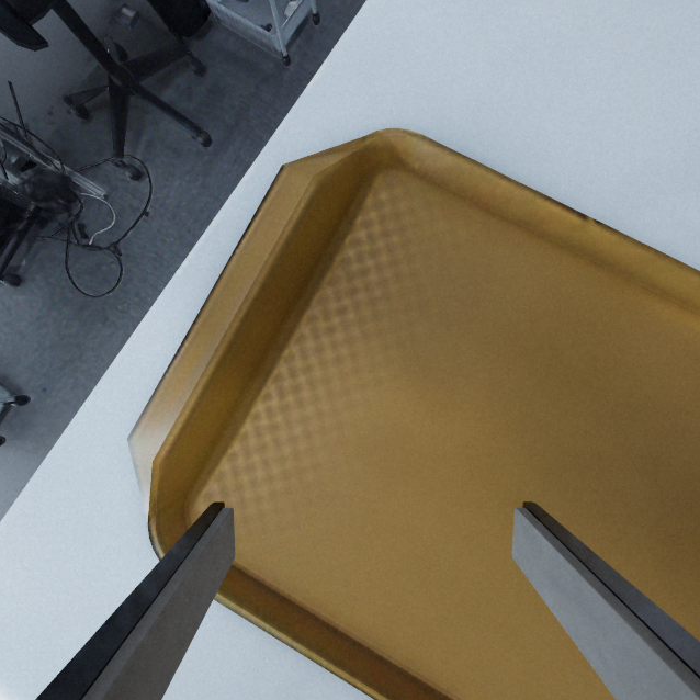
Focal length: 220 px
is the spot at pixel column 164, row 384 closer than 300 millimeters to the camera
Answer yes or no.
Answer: Yes.
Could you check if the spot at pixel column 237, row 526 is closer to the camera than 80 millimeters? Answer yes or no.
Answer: No.
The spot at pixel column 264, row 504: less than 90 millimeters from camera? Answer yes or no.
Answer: No.
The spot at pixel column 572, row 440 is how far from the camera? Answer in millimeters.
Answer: 139
